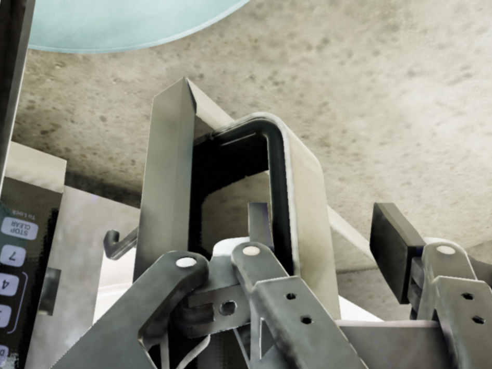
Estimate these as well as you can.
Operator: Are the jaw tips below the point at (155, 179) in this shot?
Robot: Yes.
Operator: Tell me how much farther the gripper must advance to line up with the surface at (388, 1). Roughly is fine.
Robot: Roughly 6 centimeters.
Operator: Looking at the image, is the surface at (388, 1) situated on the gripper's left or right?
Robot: Right.
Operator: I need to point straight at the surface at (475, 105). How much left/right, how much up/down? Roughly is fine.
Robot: Right 11 centimeters / up 3 centimeters.
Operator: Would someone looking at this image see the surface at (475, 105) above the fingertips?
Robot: Yes.
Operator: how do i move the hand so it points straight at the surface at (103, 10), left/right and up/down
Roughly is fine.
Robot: Left 9 centimeters / up 8 centimeters.
